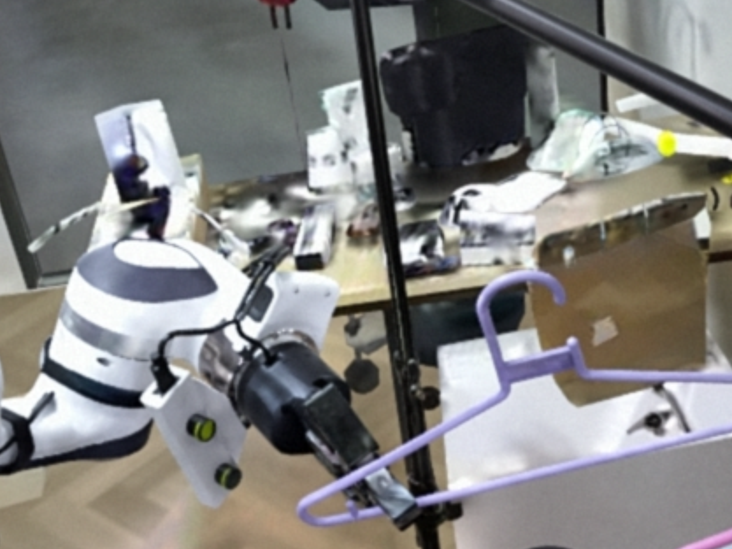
Point (134,272) and the light purple coat hanger at (560,362) sit about 35.3 centimeters from each other.
Looking at point (227,302) and the light purple coat hanger at (560,362), the one further back is point (227,302).
The range from the camera to point (476,409) is 87.3 centimeters.
